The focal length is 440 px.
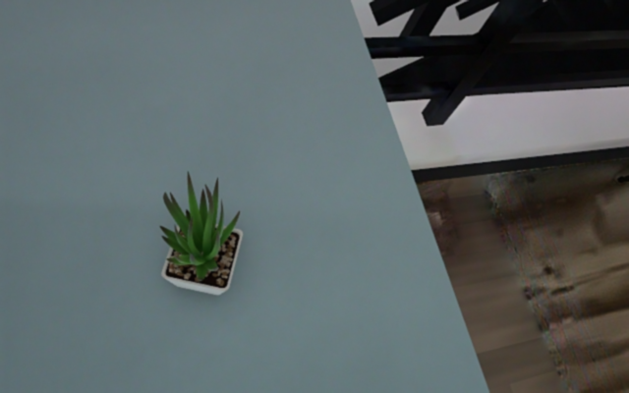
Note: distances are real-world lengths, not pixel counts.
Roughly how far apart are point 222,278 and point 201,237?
36 millimetres

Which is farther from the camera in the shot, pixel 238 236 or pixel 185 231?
pixel 238 236

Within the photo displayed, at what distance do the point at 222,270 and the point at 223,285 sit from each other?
0.037 feet

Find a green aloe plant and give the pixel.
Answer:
(192,266)

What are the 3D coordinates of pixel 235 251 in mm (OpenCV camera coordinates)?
(-63, 43, 349)

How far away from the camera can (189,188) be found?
0.964ft

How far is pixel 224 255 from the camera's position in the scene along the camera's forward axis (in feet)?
1.126

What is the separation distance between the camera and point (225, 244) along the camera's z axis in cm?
35.0

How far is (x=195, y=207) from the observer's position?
0.311 m

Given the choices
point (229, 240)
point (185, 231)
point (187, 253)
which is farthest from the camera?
point (229, 240)

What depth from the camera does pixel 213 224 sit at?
0.324m

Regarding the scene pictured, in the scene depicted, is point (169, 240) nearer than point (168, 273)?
Yes

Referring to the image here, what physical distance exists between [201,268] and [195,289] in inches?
1.64

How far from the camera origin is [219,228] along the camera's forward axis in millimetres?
299

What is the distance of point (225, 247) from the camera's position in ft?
1.144

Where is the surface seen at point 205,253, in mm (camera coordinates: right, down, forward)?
(-82, 43, 331)

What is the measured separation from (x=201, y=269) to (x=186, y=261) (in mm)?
20

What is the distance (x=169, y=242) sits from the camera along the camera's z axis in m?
0.310
